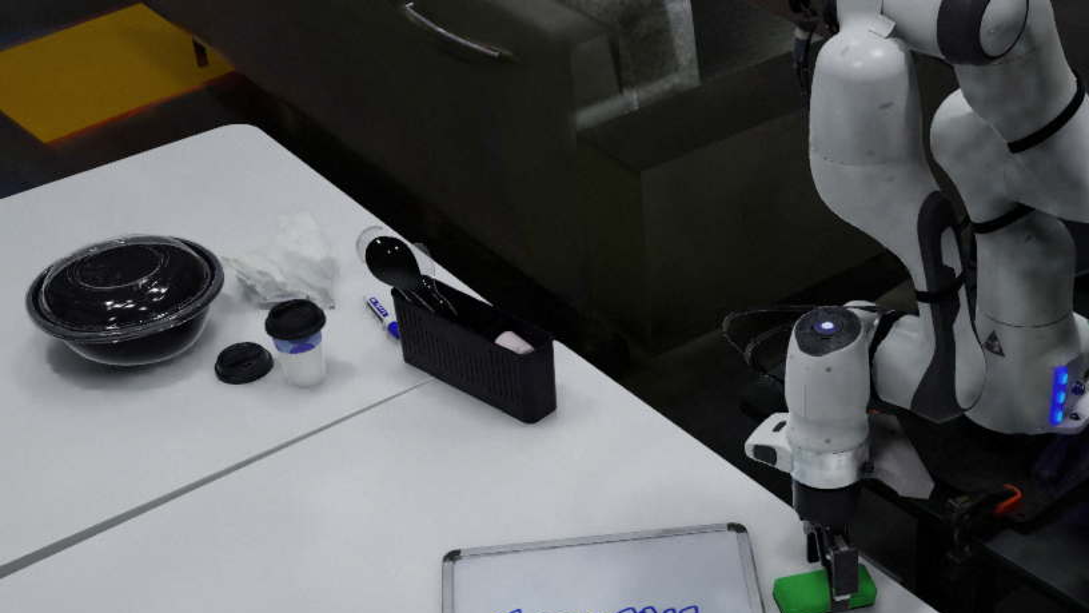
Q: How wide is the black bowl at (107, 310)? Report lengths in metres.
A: About 0.26 m.
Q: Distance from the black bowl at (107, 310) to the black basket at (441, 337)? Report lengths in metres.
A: 0.45 m
